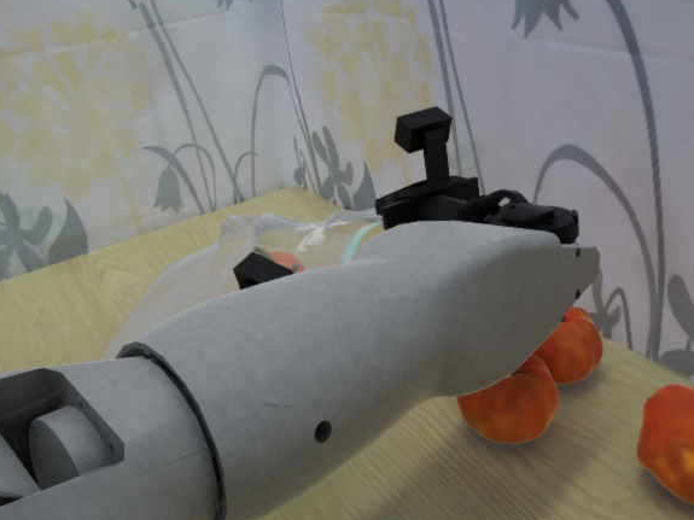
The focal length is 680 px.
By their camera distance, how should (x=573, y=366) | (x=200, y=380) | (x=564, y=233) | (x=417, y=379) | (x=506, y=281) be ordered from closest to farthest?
(x=200, y=380)
(x=417, y=379)
(x=506, y=281)
(x=564, y=233)
(x=573, y=366)

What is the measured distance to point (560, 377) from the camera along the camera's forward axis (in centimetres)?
61.0

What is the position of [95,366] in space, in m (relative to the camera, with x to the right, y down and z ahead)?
(-0.105, 0.045, 0.280)

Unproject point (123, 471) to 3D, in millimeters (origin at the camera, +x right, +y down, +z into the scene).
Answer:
(-80, 75, 240)

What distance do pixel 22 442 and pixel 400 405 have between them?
17.8cm

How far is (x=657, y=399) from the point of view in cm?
49.9

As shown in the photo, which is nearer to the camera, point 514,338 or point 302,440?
point 302,440

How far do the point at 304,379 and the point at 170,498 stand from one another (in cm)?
7.5

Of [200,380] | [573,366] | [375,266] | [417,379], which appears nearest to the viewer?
[200,380]

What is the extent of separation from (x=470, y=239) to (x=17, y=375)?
257mm

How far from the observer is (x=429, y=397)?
38.5cm

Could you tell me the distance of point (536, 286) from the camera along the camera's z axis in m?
0.431

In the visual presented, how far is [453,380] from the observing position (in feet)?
1.279

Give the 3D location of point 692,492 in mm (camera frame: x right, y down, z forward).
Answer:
(237, 160, 477)

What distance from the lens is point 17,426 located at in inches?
11.38

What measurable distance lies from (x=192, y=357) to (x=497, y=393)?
1.069ft

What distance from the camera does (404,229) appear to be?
1.464ft

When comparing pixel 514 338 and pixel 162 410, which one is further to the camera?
pixel 514 338

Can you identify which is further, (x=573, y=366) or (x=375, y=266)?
(x=573, y=366)

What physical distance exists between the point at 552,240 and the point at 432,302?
11.6 cm

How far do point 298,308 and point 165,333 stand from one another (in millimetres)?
62

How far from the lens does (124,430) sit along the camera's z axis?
251 mm

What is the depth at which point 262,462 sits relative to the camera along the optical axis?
28.1cm
